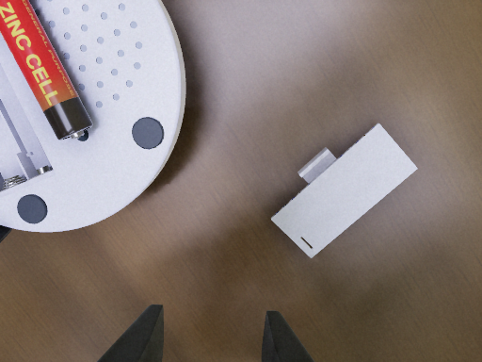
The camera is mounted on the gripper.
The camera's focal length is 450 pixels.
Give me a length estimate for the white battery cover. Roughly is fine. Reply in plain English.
Taking its longest dimension, the white battery cover measures about 2 inches.
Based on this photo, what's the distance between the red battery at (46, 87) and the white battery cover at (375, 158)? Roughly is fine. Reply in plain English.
The vector from the red battery at (46, 87) to the white battery cover at (375, 158) has a length of 4 inches.
